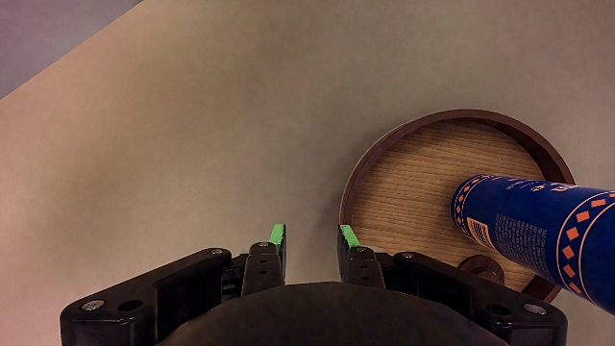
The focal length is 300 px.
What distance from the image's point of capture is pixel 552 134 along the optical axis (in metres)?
0.285

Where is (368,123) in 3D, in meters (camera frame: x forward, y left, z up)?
(0.285, -0.058, 0.047)

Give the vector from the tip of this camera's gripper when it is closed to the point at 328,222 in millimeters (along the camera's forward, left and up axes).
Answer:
(117, -19, -7)

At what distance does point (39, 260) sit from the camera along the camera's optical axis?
296 mm

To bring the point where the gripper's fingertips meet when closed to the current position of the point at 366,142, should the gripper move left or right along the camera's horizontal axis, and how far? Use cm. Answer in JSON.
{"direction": "right", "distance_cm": 5.5}

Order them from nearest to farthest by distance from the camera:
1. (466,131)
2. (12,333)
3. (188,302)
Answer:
(188,302) < (466,131) < (12,333)

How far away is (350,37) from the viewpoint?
0.916 feet

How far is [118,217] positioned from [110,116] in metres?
0.097

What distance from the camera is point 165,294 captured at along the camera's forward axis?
97mm

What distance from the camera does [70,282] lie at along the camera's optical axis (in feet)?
0.975

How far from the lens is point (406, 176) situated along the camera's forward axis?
0.781 feet

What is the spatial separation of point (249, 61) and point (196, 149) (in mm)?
96

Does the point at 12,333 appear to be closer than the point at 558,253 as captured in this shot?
No

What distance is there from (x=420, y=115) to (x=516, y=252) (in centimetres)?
15.6

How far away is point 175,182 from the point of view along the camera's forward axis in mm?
290

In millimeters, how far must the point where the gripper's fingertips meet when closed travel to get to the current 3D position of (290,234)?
121

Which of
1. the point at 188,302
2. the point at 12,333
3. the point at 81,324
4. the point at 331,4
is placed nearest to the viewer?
the point at 81,324

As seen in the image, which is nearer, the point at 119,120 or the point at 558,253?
the point at 558,253

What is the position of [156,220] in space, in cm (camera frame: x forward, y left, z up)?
(29.2, 14.7, -4.6)

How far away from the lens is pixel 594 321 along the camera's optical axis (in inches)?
11.77

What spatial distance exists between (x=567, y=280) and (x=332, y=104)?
209 millimetres

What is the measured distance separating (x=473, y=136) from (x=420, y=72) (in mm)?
84

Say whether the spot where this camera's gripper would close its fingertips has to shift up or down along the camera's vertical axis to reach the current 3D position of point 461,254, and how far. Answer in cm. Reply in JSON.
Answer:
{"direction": "down", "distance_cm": 2.4}

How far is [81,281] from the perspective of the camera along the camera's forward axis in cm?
29.7

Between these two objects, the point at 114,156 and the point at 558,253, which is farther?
the point at 114,156

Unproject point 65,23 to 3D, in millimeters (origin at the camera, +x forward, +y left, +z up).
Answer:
(1122, 901, 557)

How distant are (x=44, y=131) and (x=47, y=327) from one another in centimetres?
19.5
